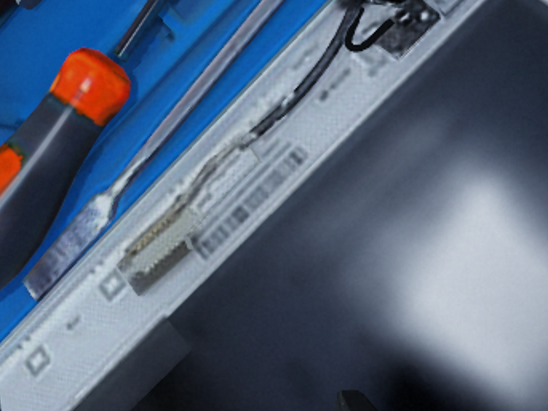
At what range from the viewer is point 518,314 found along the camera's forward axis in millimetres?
156

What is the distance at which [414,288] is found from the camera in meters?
0.161

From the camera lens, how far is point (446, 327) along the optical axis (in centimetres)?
15.9

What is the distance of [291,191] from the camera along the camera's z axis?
0.169 metres

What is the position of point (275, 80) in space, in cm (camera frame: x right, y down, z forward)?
(0.0, -3.1, 17.4)

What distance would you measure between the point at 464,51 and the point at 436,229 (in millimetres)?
39

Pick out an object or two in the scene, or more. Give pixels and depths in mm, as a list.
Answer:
- orange screwdriver (39,167): 171 mm
- metal spudger (83,223): 185 mm

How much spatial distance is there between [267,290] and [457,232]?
0.043 m

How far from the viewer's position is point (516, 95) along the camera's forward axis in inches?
6.21

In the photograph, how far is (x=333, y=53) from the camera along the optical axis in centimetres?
16.6

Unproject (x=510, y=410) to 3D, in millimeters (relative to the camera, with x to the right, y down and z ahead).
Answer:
(44, 38, 155)

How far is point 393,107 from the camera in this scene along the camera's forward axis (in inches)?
6.46

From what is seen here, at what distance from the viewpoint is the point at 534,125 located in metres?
0.157
